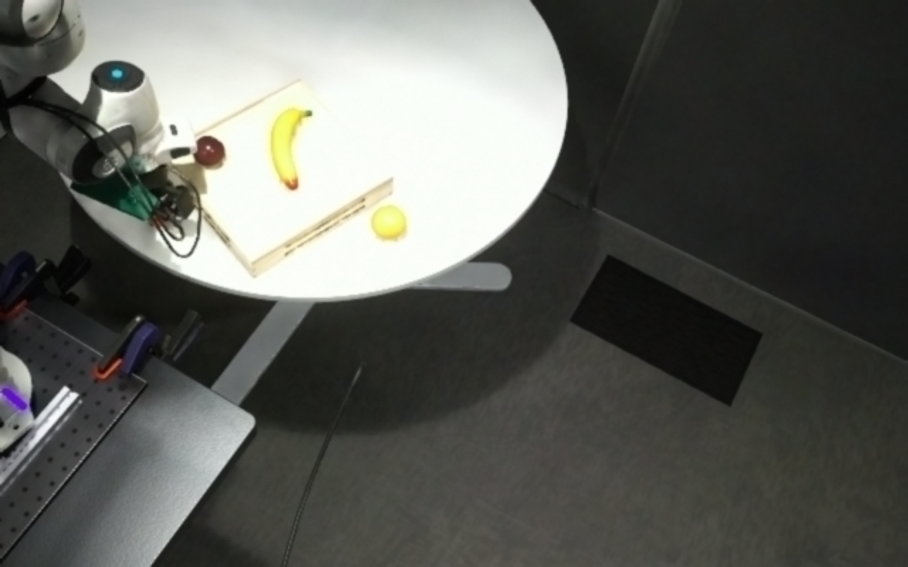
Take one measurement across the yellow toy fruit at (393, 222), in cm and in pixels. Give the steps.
Physical size: about 6.1 cm
Edge pixels: (371, 222), (407, 222)
Apparent size = 407 - 371 = 36 px
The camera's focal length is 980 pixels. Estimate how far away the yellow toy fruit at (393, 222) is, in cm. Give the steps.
Depth = focal length * physical size / apparent size = 980 * 6.1 / 36 = 166.1 cm
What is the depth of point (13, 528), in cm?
133.7
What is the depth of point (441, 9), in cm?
202.8
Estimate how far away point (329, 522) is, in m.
2.210
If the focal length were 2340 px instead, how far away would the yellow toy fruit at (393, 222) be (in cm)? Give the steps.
Depth = focal length * physical size / apparent size = 2340 * 6.1 / 36 = 396.5 cm
